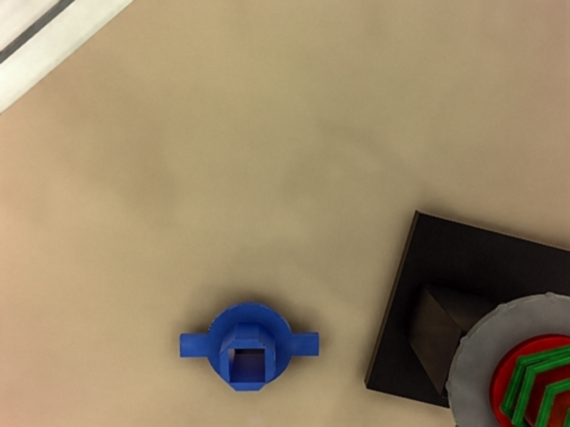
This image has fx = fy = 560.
Seen from the camera, the red flanged disc at 502,376 lies at a depth of eighteen centimetres.
Of pixel 394,201 and the spring at 554,361, the shallower in depth is the spring at 554,361.
From where the picture was taken, the blue flanged collar at 239,373 is about twenty-four centimetres away.
The camera sees pixel 509,173 at a depth of twenty-five centimetres.
Checking pixel 500,386 against pixel 85,181, the one with less depth is pixel 500,386.
The camera's distance to pixel 26,415 comes out to twenty-seven centimetres.
The straight-line distance between the spring at 554,361 and the blue flanged collar at 239,373 is twelve centimetres.
The depth of pixel 166,421 is twenty-seven centimetres.
